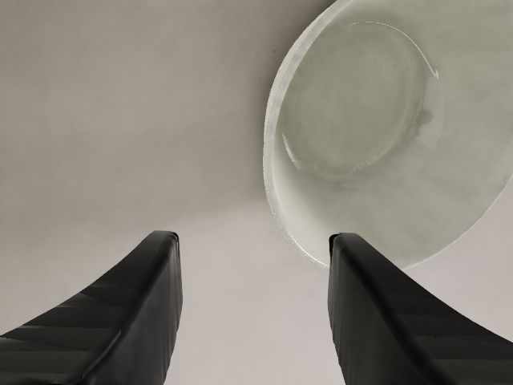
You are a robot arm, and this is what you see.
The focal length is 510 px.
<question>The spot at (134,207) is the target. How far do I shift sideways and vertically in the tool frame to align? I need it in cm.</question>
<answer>5.3 cm to the left; 3.2 cm down.</answer>
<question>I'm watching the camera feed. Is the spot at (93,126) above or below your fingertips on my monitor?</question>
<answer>Above.</answer>
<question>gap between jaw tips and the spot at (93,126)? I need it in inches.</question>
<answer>4.4 in.</answer>
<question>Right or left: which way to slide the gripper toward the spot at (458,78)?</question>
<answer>Right.</answer>
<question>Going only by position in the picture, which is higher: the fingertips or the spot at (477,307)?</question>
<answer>The fingertips.</answer>
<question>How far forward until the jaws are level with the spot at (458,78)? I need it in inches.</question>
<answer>5.3 in.</answer>
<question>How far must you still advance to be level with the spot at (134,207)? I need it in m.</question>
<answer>0.098 m.</answer>
